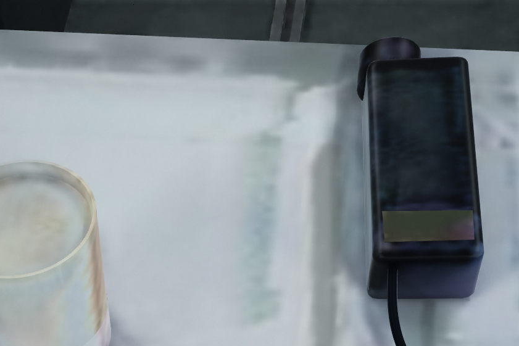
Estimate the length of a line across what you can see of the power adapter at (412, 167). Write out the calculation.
Real span: about 4.9 cm
Edges: (363, 170), (477, 165)
Apparent span = sqrt((477 - 363)^2 + (170 - 165)^2) = 114 px
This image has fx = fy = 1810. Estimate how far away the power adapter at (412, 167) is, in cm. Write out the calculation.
Depth = focal length * real span / apparent span = 1810 * 4.9 / 114 = 77.8 cm
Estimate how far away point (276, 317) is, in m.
0.727
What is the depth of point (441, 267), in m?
0.709
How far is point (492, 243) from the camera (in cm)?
74.3
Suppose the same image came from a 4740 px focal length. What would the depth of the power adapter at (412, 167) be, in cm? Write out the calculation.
Depth = focal length * real span / apparent span = 4740 * 4.9 / 114 = 203.7 cm
